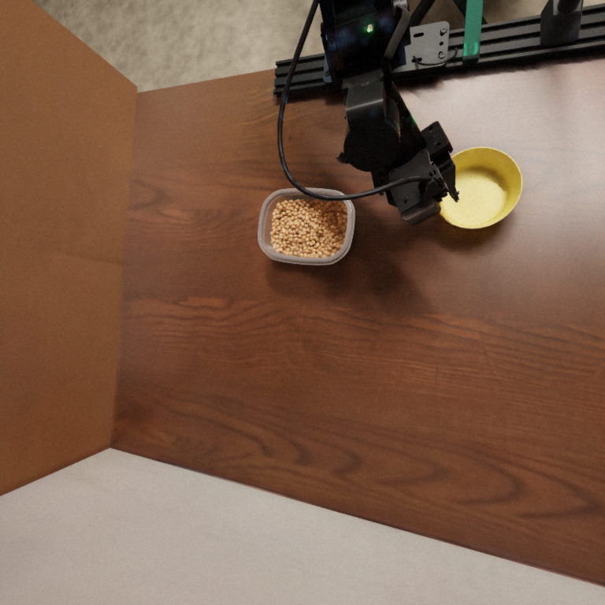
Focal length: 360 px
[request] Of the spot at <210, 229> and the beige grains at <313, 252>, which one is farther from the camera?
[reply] spot at <210, 229>
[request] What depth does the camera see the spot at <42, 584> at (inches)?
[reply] 16.9
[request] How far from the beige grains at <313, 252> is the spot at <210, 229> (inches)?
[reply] 10.1
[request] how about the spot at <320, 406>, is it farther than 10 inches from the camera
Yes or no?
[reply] yes
